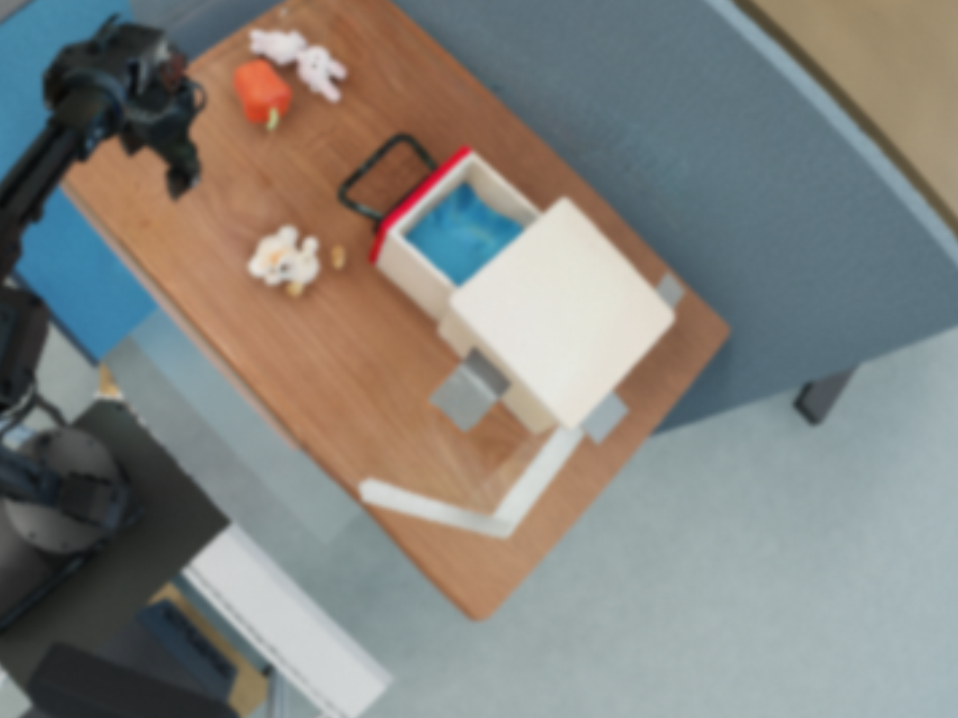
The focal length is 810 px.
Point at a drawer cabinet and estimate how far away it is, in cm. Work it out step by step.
Pixel: (584, 319)
Edge pixels: (495, 256), (615, 384)
Span in pixels = sqrt((615 - 495)^2 + (384 - 256)^2) = 175 px
Actual span ≈ 14.9 cm
Distance = focal length * actual span / span in pixels = 810 * 14.9 / 175 = 69.0 cm
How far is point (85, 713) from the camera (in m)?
0.289
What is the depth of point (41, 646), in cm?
60.4
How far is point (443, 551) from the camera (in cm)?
70.3
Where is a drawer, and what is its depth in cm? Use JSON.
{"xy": [392, 236], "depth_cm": 69.1}
